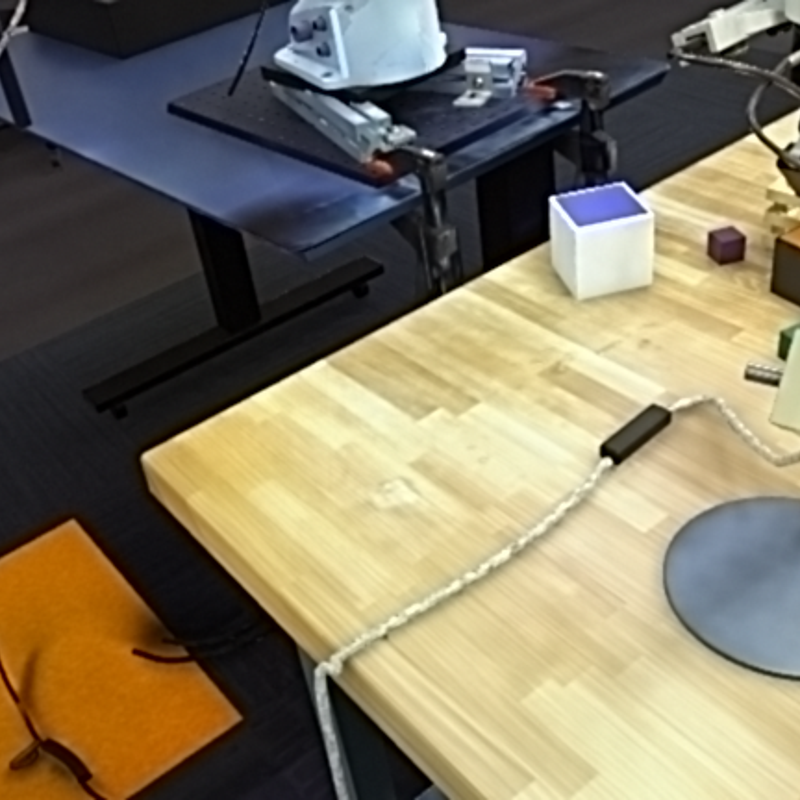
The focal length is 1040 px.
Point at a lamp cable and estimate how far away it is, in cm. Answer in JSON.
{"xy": [660, 417], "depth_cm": 76.0}
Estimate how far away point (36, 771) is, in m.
1.468
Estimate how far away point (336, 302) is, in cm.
241.0
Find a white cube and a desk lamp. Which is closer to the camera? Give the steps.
White cube: at (599, 262), depth ≈ 91.0 cm
Desk lamp: at (747, 578), depth ≈ 63.1 cm
Comparison: 63.1 < 91.0
Answer: desk lamp
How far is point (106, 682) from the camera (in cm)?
158.2
